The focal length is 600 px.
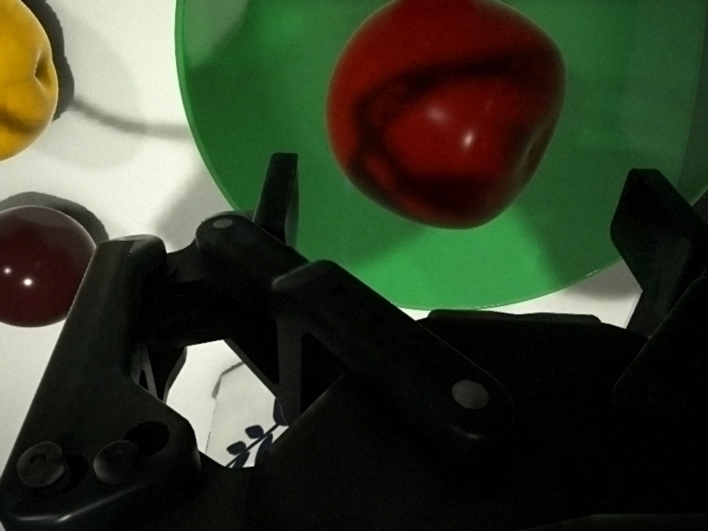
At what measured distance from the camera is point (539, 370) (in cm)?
9.2

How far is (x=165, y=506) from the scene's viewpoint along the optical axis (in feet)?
0.24

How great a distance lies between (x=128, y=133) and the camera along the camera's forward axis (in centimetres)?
25.0

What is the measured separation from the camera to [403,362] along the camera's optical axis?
83 mm

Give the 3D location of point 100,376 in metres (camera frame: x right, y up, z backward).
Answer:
(-0.035, -0.016, -0.084)

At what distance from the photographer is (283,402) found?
113 millimetres

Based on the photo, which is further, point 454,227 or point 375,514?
point 454,227

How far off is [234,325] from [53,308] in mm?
160

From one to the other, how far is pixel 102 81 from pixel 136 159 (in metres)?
0.04

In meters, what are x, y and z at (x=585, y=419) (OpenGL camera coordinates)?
(0.032, -0.022, -0.084)

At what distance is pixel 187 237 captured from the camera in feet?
0.93

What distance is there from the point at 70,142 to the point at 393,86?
0.15 m

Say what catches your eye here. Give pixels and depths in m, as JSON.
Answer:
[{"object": "red fruit", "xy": [473, 109], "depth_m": 0.164}]

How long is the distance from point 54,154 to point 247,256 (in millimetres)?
189

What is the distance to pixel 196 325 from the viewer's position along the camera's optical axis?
0.12 m

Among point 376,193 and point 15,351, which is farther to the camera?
point 15,351

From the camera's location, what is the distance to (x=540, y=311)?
31.9 cm

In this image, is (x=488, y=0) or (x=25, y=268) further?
(x=25, y=268)
